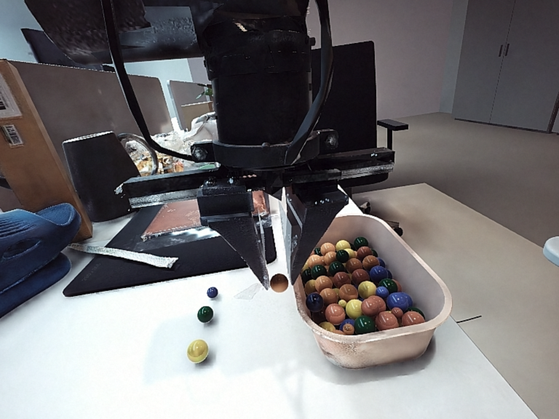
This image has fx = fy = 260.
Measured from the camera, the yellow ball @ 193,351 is 219 millimetres away.
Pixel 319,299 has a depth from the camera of 227 millimetres.
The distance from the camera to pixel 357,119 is 1625 millimetres.
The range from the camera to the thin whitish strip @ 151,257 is 361 millimetres.
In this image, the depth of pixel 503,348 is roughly 932 millimetres.
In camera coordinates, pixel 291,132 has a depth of 133 millimetres.
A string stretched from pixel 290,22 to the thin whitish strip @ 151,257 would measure 343 millimetres.
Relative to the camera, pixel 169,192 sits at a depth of 154 millimetres.
